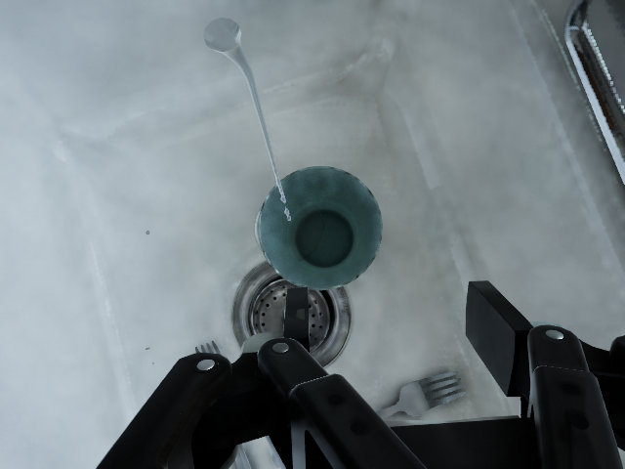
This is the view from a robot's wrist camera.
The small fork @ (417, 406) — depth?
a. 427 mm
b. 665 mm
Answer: a
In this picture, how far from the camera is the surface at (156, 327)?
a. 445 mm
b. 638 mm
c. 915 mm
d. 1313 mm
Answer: a
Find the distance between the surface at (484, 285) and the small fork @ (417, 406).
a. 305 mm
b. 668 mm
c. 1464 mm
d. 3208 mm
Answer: a
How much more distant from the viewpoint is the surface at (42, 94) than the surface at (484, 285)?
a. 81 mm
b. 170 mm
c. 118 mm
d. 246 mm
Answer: d
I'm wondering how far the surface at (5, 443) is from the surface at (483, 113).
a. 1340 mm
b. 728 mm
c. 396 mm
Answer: c
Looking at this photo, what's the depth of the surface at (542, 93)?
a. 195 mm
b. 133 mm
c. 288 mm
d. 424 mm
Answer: c
